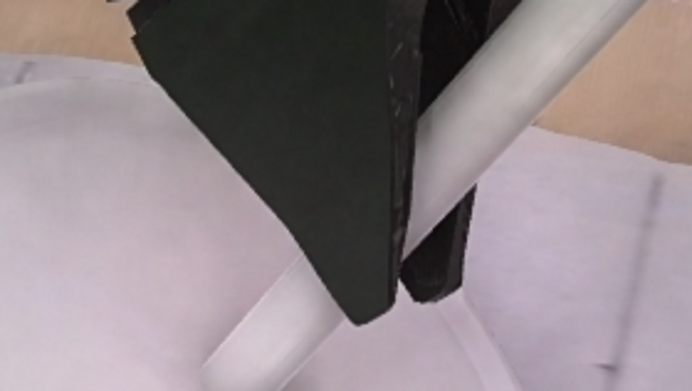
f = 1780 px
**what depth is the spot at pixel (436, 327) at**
51.6 cm

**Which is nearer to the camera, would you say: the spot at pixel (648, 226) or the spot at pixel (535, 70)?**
the spot at pixel (535, 70)

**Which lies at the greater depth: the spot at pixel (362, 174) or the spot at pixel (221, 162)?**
the spot at pixel (221, 162)

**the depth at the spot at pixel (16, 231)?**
44.7 cm

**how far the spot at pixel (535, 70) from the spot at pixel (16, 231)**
15.1 cm

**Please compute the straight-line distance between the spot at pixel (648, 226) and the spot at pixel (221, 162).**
19.3 cm

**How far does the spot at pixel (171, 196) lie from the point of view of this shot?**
48.7 cm

